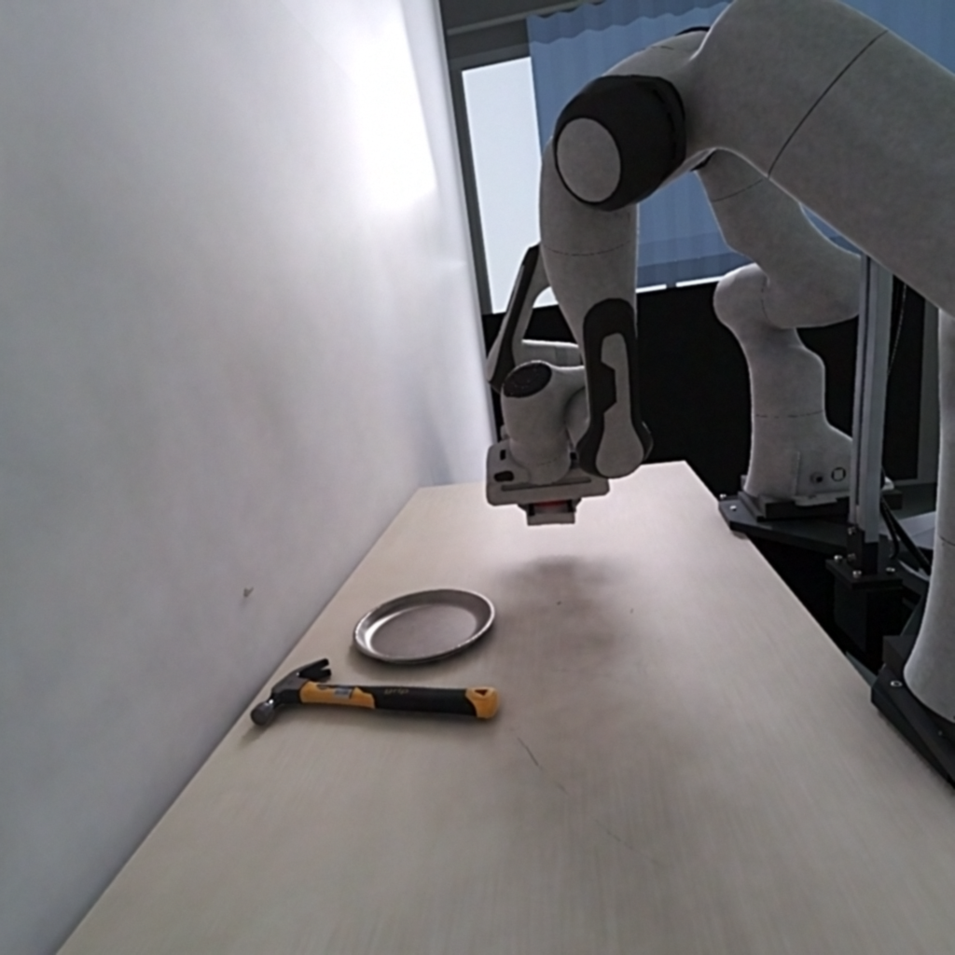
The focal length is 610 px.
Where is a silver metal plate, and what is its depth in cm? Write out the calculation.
Position in the image: (458, 612)
Opposite edges: (353, 640), (494, 612)
Apparent size = √((494 − 353)² + (640 − 612)²) = 144 px
True size ≈ 19.9 cm
Distance = focal length × true size ÷ apparent size = 610 × 19.9 ÷ 144 = 84.3 cm
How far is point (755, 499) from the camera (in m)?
1.061
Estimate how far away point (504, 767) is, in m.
0.585
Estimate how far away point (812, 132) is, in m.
0.422
